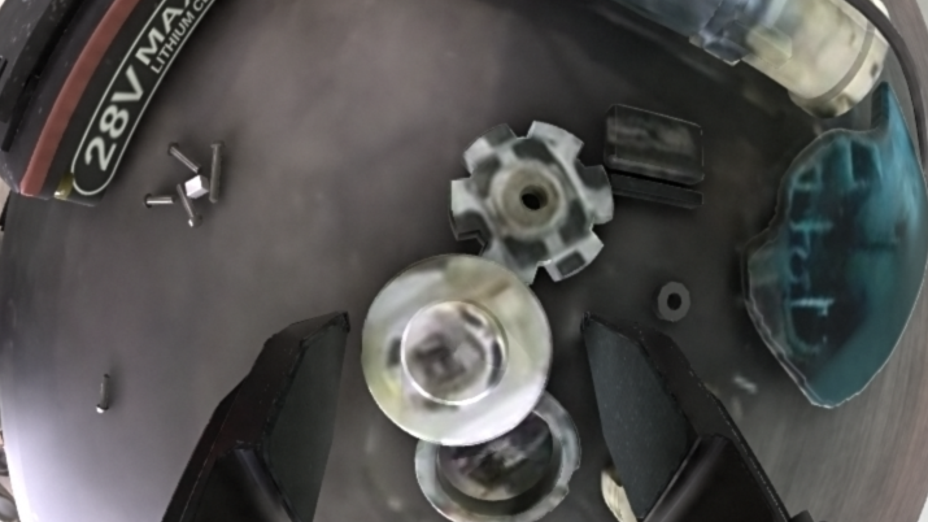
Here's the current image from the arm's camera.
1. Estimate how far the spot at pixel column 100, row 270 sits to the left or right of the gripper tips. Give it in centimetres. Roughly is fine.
12 cm left
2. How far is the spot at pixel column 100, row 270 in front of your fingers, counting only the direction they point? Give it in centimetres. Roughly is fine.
1 cm
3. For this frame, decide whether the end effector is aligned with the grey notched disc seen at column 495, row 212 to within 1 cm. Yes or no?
no
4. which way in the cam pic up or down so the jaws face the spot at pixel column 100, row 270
up
